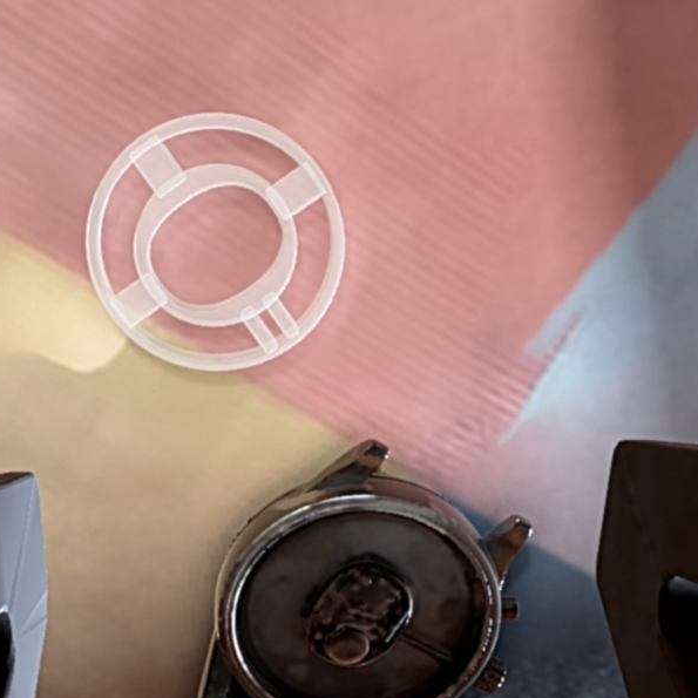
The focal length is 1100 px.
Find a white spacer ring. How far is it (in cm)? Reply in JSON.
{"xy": [154, 164], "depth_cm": 14.8}
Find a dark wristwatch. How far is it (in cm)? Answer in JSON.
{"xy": [357, 576], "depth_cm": 16.7}
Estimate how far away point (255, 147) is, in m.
0.15
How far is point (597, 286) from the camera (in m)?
0.16
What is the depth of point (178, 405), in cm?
16.6
